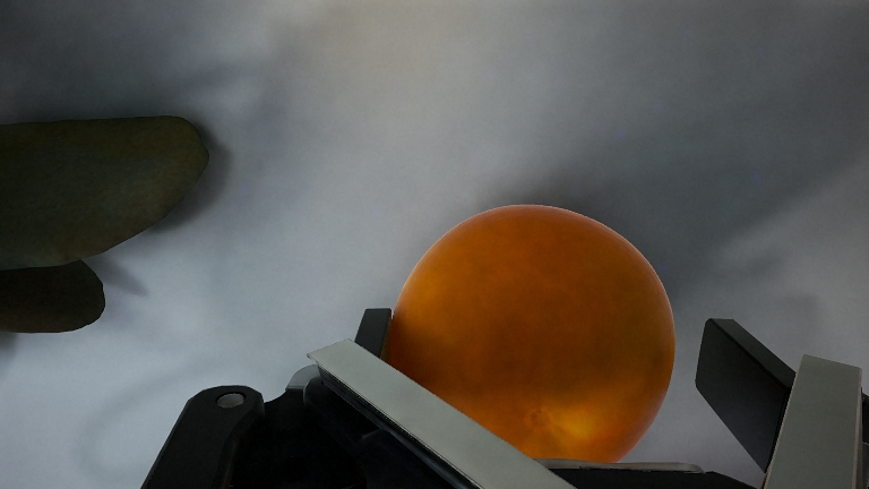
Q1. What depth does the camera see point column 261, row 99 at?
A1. Roughly 16.9 centimetres.

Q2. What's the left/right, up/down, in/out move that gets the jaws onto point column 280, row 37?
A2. 7.5 centimetres to the left, 8.1 centimetres up, 1.7 centimetres forward.

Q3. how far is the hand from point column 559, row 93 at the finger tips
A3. Roughly 6.8 centimetres.

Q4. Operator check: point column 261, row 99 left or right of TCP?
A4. Left.

